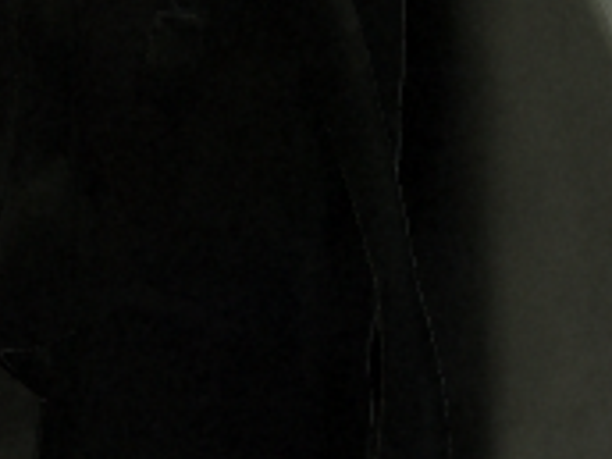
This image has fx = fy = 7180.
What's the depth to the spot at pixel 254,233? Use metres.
2.84m

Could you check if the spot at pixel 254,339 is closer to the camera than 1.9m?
no

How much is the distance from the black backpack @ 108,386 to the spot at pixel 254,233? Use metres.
0.10m

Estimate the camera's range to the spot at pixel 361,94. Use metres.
2.83m

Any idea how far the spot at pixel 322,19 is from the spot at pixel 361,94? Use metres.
0.03m

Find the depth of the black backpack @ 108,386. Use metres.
2.90m

